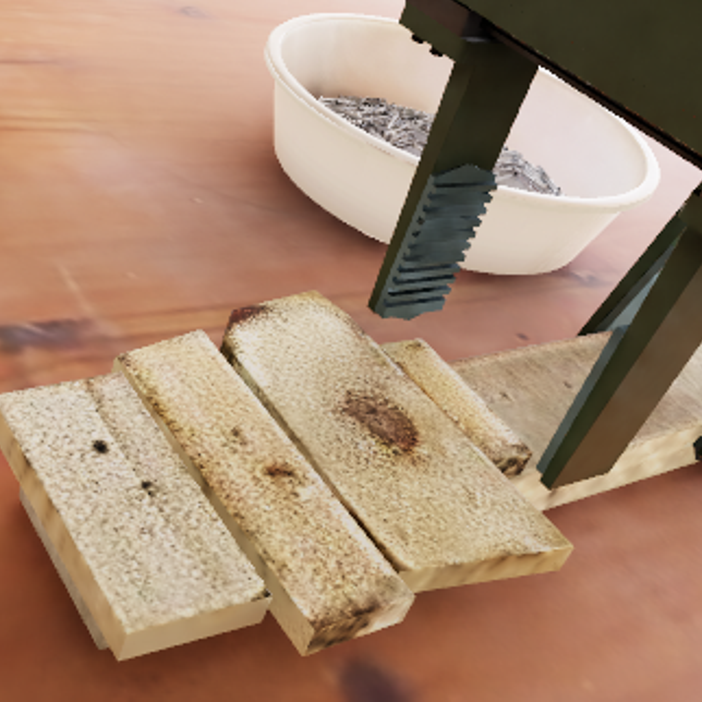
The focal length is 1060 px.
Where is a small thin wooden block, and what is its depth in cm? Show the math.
Location: (511, 443)
Endpoints: (400, 342), (523, 468)
Size in pixels = √((523 - 400)² + (468 - 342)²) = 176 px
True size ≈ 5.0 cm
Depth = focal length × true size / size in pixels = 1060 × 5.0 / 176 = 30.1 cm
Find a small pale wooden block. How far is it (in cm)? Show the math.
Location: (99, 487)
Endpoints: (54, 548), (189, 474)
Size in pixels = √((189 - 54)² + (548 - 474)²) = 154 px
True size ≈ 3.5 cm
Depth = focal length × true size / size in pixels = 1060 × 3.5 / 154 = 24.1 cm
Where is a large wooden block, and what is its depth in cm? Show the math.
Location: (395, 430)
Endpoints: (240, 308), (501, 577)
Size in pixels = √((501 - 240)² + (577 - 308)²) = 375 px
True size ≈ 10.0 cm
Depth = focal length × true size / size in pixels = 1060 × 10.0 / 375 = 28.3 cm
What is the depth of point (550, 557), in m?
0.25
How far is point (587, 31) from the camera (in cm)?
22.8
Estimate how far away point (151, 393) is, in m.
0.26
